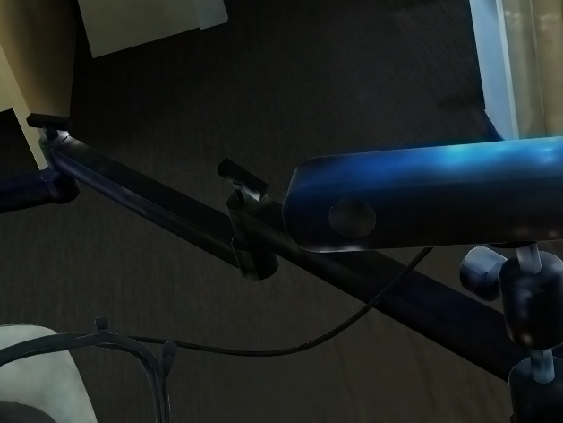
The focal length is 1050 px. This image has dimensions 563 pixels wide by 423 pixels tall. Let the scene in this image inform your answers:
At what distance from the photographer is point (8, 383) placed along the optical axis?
505 millimetres

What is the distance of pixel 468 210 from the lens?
1.317ft

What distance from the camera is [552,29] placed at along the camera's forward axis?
5.795ft

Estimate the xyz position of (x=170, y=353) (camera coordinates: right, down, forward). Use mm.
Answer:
(-51, 65, 475)

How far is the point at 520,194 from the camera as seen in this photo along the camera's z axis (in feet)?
1.294

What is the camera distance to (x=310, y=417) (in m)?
1.754

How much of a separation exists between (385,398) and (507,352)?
128.0 cm

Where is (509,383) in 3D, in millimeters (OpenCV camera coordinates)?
(99, 75, 468)

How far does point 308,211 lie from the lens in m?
0.414

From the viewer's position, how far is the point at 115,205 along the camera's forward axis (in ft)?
7.943

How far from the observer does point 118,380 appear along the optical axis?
193.1 cm

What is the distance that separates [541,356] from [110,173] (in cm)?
40.1

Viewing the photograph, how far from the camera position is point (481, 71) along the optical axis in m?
2.135

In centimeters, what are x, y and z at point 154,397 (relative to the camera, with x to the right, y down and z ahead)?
(-5.7, 8.3, 46.7)
